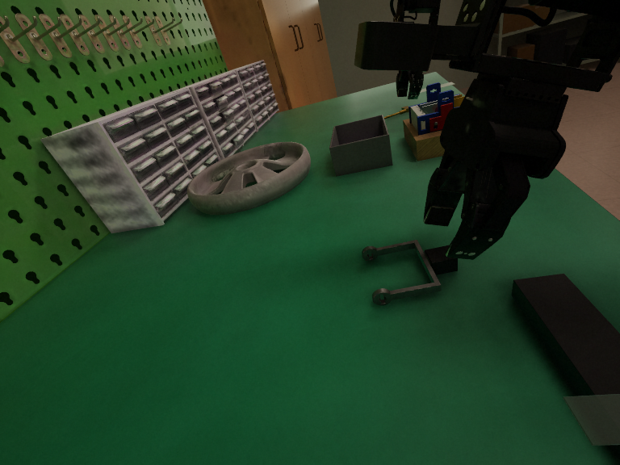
Camera distance of the drawer cabinet seen at column 159, row 150?
657 mm
Camera distance of the gray wheel seen at column 257, row 162?
680 mm
Camera distance of the container seen at column 375, row 152?
570 mm
Camera distance of the spot at pixel column 222, row 121?
921 mm
Camera distance of the spot at pixel column 240, row 100?
1069 mm
Camera distance of the handle seen at column 429, row 261?
315 mm
Would the bar seen at column 598, row 362 be farther from the viewpoint than the spot at pixel column 203, row 27? Write 1 for yes and 0 for no.
0
